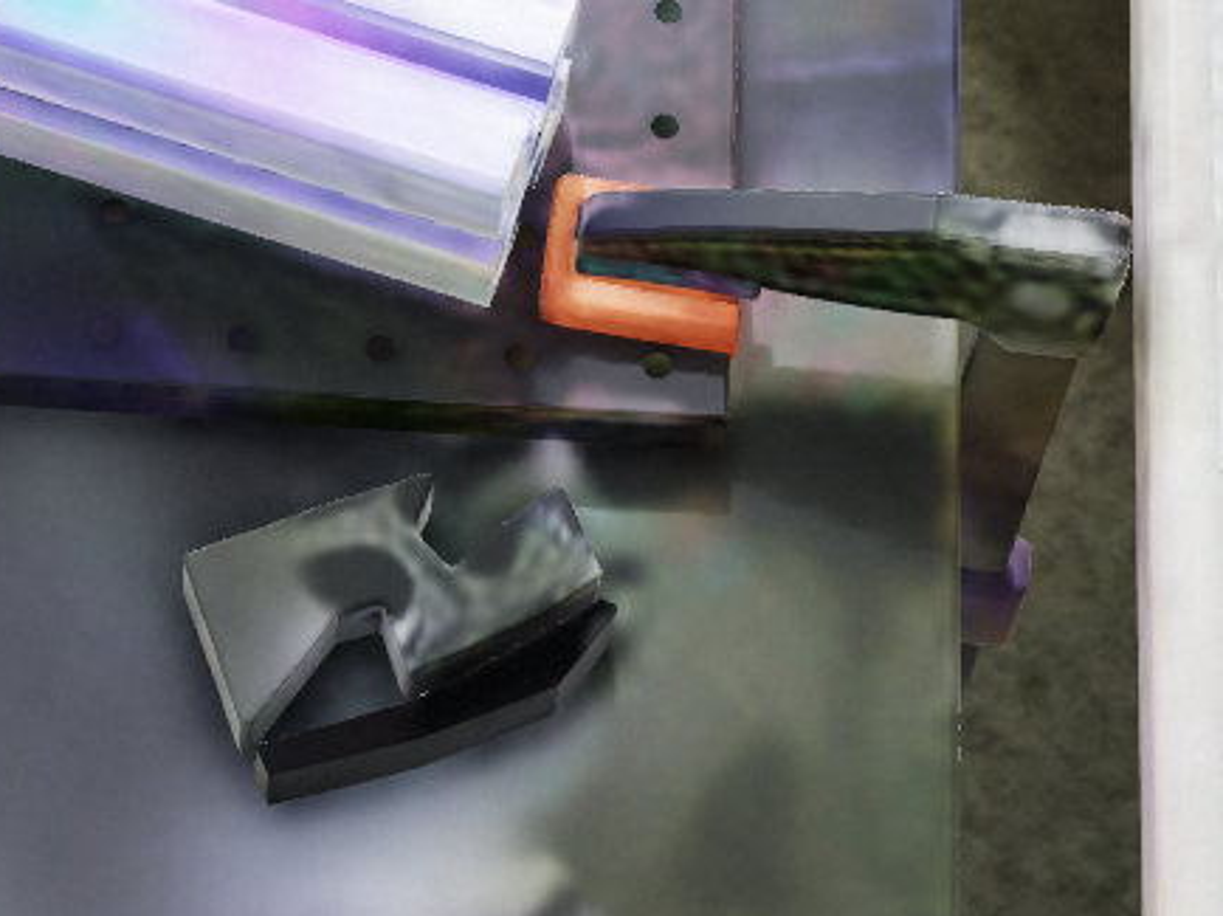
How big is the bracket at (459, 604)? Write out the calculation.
Physical size: about 7.1 cm
Edges: (217, 690), (594, 558)
Apparent size = sqrt((594 - 217)^2 + (690 - 558)^2) = 399 px
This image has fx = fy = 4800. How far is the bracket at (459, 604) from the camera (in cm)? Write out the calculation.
Depth = focal length * physical size / apparent size = 4800 * 7.1 / 399 = 85.4 cm
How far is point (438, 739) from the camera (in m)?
0.834
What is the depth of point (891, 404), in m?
0.877
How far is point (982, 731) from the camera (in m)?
1.646
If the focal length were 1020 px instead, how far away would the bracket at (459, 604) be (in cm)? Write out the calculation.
Depth = focal length * physical size / apparent size = 1020 * 7.1 / 399 = 18.2 cm
